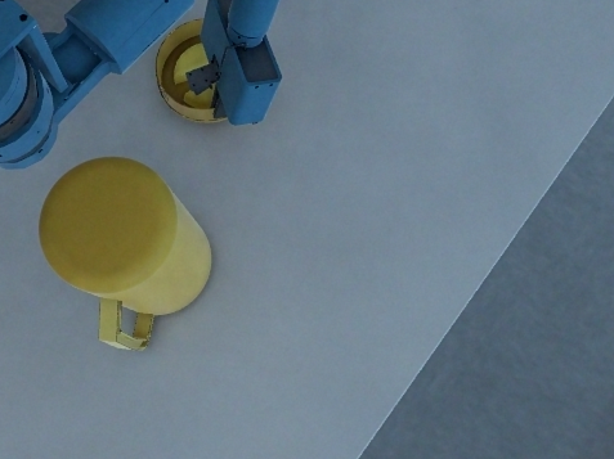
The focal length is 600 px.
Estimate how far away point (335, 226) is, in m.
0.825
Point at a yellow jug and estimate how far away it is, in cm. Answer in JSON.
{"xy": [147, 234], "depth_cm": 57.6}
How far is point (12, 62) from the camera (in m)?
0.380
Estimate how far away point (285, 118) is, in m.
0.869
